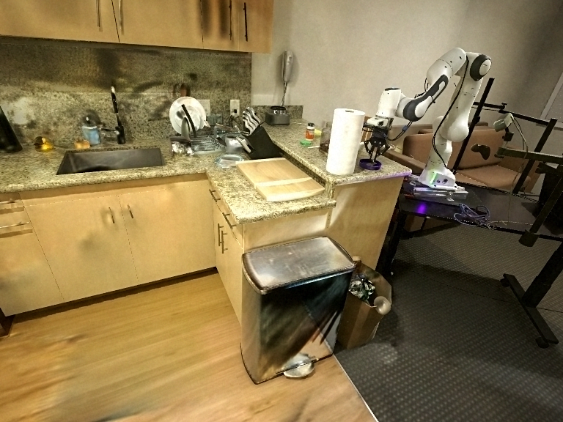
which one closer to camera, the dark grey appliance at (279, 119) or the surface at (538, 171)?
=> It looks like the surface at (538, 171) is nearer.
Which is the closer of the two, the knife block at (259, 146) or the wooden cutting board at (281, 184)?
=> That's the wooden cutting board.
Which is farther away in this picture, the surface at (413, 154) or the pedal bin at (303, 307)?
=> I think the surface at (413, 154).
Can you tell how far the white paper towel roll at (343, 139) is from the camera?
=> The depth is 1.3 metres.
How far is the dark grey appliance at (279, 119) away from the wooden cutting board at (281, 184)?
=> Around 0.8 metres, point to point.
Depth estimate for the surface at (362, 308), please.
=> Estimated at 1.5 metres.
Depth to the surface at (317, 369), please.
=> Its depth is about 1.5 metres.
